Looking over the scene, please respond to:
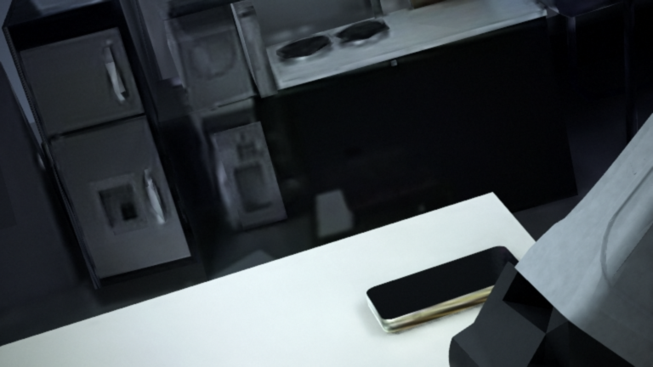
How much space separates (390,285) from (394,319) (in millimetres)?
66

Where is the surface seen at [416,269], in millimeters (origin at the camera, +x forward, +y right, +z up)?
(1411, 91, -87)

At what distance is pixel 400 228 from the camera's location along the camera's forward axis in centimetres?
150.2

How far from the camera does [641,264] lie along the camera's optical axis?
61.0cm

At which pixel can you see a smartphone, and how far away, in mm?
[485, 270], 1344 mm

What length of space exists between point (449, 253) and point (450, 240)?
1.08 inches

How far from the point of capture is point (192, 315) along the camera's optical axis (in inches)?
56.45

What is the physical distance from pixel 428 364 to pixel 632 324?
647 millimetres

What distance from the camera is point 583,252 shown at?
0.62 m

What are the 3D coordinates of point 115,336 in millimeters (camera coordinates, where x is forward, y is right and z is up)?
(1431, -217, -157)

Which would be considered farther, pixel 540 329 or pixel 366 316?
pixel 366 316

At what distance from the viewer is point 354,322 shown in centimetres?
134.5

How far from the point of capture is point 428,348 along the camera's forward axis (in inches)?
50.08

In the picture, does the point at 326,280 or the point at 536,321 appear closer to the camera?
the point at 536,321

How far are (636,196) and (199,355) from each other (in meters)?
0.81

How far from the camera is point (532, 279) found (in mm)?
637

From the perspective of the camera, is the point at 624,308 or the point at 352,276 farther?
the point at 352,276

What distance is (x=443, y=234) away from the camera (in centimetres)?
146.5
